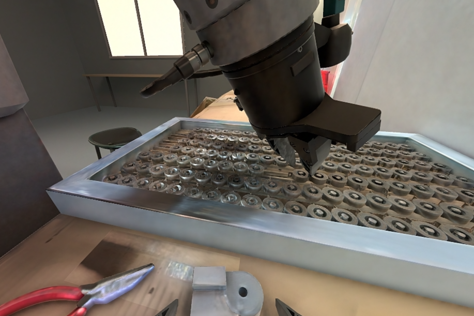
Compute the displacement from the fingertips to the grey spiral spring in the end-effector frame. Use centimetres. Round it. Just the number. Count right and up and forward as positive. [+24, +5, +8]
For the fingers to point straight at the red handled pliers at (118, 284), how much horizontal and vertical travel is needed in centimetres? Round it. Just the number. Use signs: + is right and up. [-8, +0]
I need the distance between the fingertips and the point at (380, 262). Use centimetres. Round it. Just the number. 11
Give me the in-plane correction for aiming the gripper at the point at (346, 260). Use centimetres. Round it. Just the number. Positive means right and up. [+9, +2]
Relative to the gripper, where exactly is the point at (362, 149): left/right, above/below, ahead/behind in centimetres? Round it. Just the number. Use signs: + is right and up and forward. [+24, +11, +18]
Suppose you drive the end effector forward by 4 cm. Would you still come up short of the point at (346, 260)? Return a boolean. False
